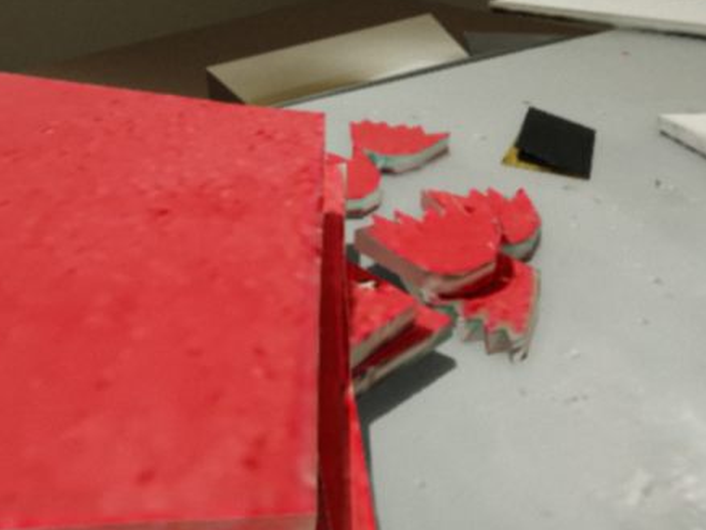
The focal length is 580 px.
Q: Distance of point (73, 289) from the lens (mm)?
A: ~123 millimeters.
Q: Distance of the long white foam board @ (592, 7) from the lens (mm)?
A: ~581 millimeters.
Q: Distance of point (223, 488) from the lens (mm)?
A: ~90 millimeters.
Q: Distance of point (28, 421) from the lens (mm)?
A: ~96 millimeters.
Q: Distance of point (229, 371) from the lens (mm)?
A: ~107 millimeters.
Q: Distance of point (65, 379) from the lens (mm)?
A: ~104 millimeters.
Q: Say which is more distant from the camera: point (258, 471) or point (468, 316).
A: Point (468, 316).
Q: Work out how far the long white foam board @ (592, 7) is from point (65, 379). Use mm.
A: ~618 millimeters.
